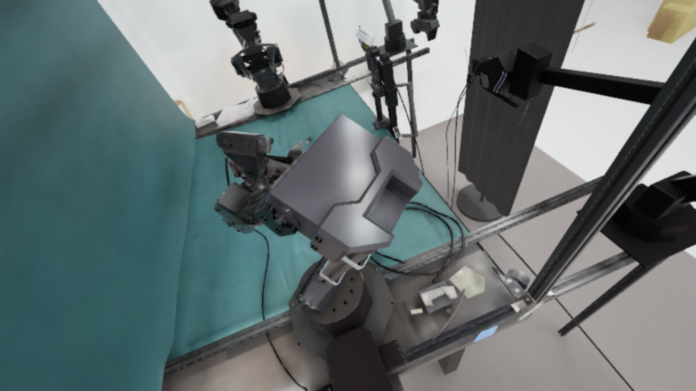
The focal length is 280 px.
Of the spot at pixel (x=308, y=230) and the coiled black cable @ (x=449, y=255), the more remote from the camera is the coiled black cable @ (x=449, y=255).
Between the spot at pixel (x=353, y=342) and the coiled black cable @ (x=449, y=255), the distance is 26.4 centimeters.
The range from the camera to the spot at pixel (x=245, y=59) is 84.5 centimeters.
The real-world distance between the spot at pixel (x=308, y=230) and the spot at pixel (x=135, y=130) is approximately 92.2 centimeters.
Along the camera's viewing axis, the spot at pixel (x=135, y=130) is 83.9 centimeters out.
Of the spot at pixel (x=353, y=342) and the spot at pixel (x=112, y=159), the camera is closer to the spot at pixel (x=353, y=342).
